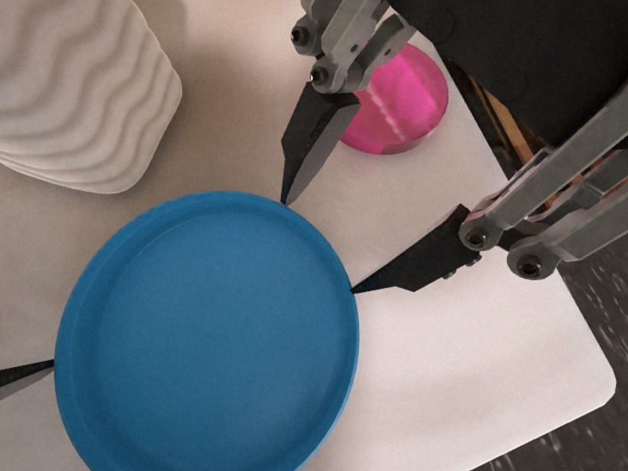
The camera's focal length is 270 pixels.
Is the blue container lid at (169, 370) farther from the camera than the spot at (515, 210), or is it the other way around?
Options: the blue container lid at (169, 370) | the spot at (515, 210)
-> the blue container lid at (169, 370)
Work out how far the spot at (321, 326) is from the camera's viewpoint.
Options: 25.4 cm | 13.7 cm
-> 13.7 cm
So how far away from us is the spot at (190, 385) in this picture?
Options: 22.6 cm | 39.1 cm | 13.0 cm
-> 13.0 cm
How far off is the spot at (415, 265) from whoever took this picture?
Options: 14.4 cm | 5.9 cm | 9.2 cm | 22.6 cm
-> 9.2 cm
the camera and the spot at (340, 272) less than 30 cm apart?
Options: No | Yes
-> Yes
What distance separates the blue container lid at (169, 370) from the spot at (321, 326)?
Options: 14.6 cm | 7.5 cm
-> 7.5 cm
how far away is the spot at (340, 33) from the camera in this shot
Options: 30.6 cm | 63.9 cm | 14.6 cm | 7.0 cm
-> 7.0 cm
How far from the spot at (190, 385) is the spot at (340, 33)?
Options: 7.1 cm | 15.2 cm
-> 15.2 cm
